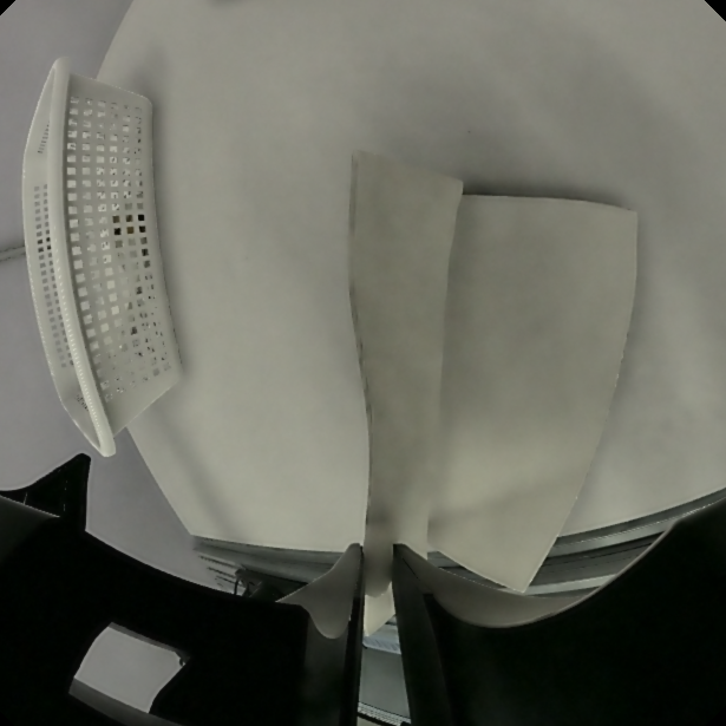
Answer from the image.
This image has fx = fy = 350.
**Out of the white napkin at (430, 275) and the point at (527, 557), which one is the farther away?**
point at (527, 557)

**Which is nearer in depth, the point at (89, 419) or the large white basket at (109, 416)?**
large white basket at (109, 416)

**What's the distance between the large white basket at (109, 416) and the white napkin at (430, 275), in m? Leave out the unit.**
0.258

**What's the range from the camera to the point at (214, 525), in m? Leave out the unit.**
0.425

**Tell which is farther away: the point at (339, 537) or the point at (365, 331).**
point at (339, 537)

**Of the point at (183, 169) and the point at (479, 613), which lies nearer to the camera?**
point at (479, 613)

